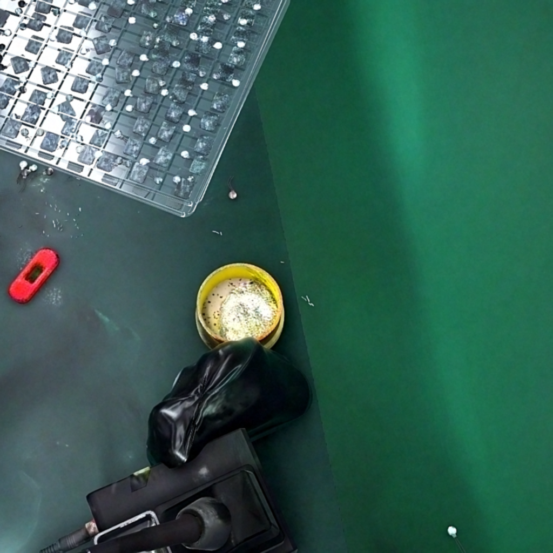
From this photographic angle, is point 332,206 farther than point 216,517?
Yes

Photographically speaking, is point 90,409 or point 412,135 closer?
point 90,409

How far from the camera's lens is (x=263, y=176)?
113.2 cm

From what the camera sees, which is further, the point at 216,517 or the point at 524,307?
the point at 524,307

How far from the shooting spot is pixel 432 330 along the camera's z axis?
107.8 cm

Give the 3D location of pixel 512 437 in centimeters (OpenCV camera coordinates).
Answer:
(22.1, 15.1, 104.2)

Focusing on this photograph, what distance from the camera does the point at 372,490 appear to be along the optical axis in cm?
102.2

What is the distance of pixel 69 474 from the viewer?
1021 mm

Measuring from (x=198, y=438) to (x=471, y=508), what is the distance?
274 mm

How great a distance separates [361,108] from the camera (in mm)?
1162

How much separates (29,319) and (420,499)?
0.41 m

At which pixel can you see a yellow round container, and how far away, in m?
(261, 277), 1.061 m

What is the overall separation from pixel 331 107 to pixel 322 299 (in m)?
0.21

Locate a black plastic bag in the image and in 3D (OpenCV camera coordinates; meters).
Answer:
(254, 396), at (-0.019, 0.103, 0.956)

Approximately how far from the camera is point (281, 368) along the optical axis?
1.01 meters

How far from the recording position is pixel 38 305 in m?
1.08

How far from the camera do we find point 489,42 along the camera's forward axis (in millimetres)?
1194

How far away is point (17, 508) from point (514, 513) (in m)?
0.45

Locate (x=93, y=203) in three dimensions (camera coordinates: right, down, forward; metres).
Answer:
(-0.185, -0.073, 1.117)
